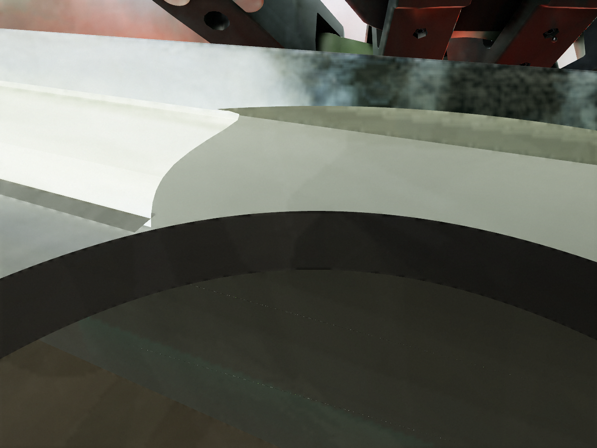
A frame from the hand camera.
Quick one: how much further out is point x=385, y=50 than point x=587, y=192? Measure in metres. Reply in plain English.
That's about 0.065 m.
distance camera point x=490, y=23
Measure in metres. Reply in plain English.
I'd say 0.085 m.
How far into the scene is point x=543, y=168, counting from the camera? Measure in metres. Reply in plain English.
The camera is 0.021 m from point x=543, y=168.
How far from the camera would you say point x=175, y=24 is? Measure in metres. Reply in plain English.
Roughly 0.368 m from the viewpoint.
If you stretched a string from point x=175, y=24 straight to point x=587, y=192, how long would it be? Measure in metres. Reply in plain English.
That's roughly 0.406 m.
